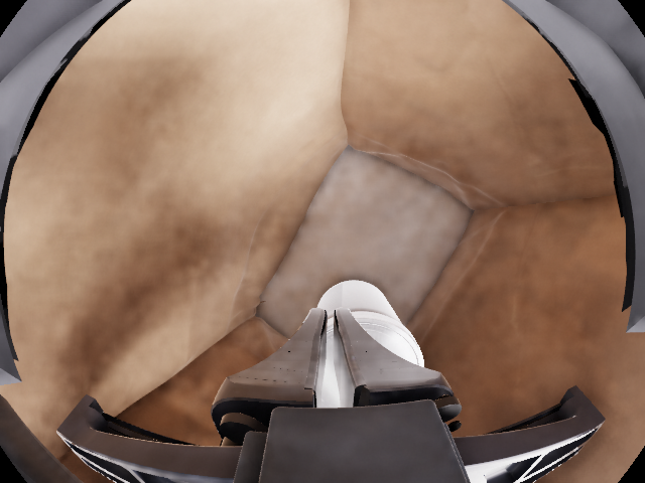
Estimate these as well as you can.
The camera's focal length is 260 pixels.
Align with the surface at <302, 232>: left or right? left
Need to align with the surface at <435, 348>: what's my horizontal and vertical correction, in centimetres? right 8.1 cm, then down 5.4 cm
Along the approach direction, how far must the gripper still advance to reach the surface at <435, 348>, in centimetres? 4.0 cm
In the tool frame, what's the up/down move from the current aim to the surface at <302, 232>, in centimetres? up 0.9 cm
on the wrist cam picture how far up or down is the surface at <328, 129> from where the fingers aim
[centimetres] up 10.1 cm
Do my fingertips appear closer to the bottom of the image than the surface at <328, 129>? yes
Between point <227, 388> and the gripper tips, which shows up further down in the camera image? point <227, 388>
